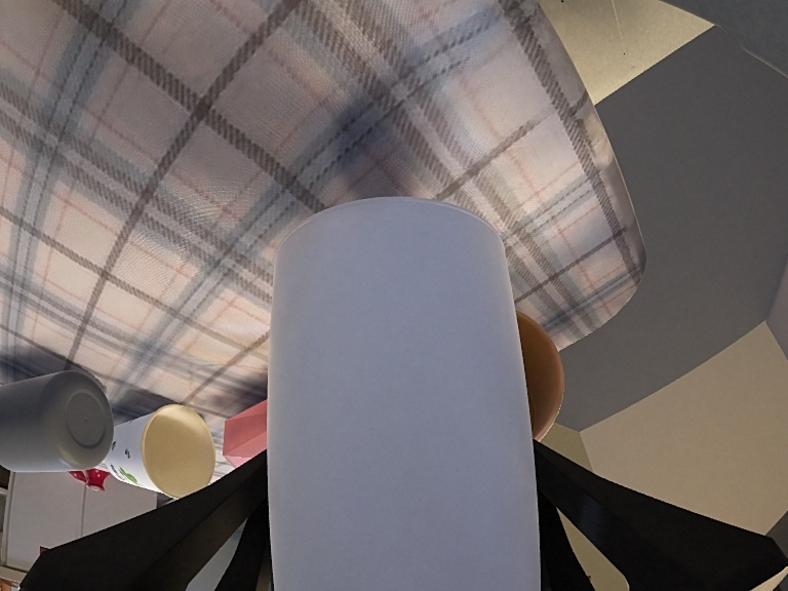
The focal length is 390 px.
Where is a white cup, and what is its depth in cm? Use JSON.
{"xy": [386, 371], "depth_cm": 7.3}
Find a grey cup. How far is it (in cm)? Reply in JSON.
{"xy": [67, 403], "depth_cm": 18.2}
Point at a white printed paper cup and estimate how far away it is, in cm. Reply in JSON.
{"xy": [141, 452], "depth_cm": 21.6}
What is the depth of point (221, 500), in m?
0.066
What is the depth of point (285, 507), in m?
0.071
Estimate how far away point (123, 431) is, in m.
0.241
